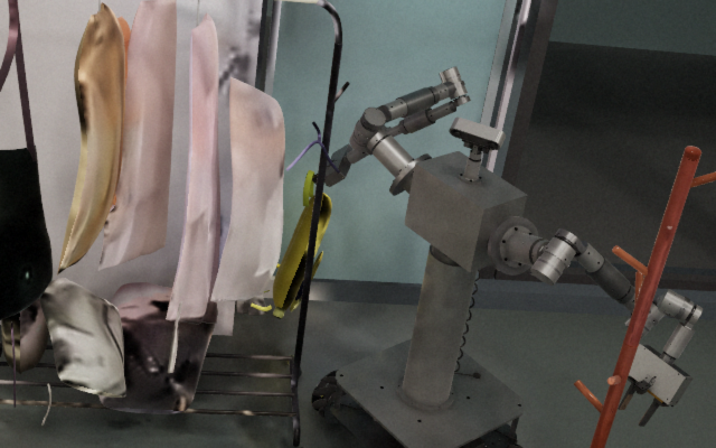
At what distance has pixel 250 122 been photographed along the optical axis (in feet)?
10.591

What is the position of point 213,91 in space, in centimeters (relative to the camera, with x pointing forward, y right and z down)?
(322.4, -42.1, -38.6)

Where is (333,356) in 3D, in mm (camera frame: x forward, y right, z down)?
(4214, -91, 504)

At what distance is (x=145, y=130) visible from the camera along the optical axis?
3.361 meters

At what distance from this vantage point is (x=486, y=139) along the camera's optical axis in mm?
3088

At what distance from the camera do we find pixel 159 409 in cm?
359.0

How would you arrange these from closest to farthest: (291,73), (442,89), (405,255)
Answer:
(442,89) → (291,73) → (405,255)

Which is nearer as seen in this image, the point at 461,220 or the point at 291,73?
the point at 461,220

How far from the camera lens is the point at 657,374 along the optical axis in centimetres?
275.7

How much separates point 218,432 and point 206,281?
23.82 inches

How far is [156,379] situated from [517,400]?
1189 millimetres

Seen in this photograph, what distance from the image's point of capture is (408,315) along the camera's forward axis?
450.6cm

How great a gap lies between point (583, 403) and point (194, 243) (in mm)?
1689

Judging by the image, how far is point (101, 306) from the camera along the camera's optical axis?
3.643m

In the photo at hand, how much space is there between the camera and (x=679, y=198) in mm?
2197

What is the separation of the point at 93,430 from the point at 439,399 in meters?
1.162

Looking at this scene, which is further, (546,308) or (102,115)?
(546,308)
